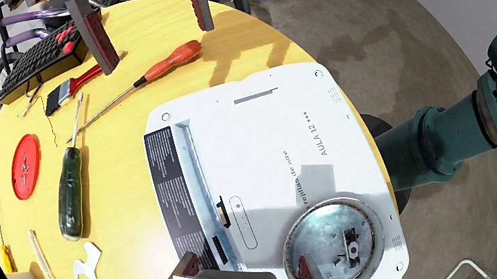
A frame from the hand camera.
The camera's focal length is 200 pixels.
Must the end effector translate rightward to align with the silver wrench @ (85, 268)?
nope
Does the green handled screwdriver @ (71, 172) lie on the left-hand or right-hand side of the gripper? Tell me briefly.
The green handled screwdriver @ (71, 172) lies to the gripper's left.
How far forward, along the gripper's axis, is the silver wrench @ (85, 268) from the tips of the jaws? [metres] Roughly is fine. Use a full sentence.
Only counting the approach direction, the silver wrench @ (85, 268) is forward of the fingertip plane by 0.03 metres.
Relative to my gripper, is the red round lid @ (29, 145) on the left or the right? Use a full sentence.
Relative to the end effector, the red round lid @ (29, 145) falls on the left.
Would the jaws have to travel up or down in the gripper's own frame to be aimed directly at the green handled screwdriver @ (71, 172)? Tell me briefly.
Shift up.
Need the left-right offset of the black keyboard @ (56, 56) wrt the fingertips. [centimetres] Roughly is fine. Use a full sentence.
Relative to the jaws, the side-to-side position of the black keyboard @ (56, 56) is 34 centimetres left.
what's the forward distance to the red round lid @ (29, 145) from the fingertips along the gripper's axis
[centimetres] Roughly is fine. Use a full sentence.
The red round lid @ (29, 145) lies ahead of the gripper tips, along the gripper axis, by 8 centimetres.
